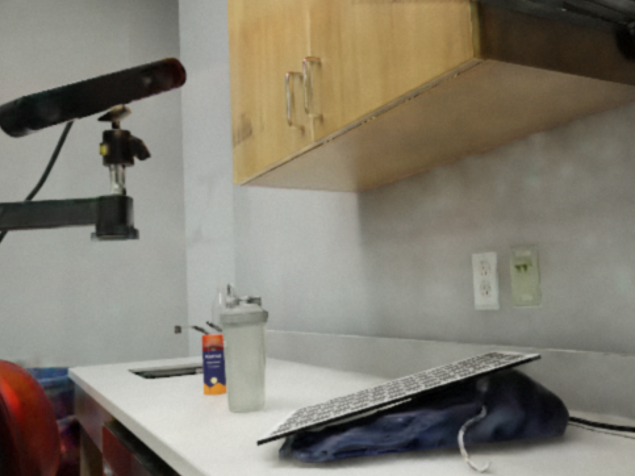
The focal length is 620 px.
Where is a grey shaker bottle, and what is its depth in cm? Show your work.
Pixel: (249, 321)
Edge pixels: (243, 297), (243, 412)
Size in pixels = 412 - 297 = 115 px
Actual size: about 21.7 cm
Distance from the camera = focal length * actual size / size in pixels = 620 * 21.7 / 115 = 117.0 cm
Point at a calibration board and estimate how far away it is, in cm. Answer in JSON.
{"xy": [346, 412], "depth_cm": 81.6}
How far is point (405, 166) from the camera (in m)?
1.373
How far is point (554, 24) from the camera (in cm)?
82.2
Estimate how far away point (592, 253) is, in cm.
103.2
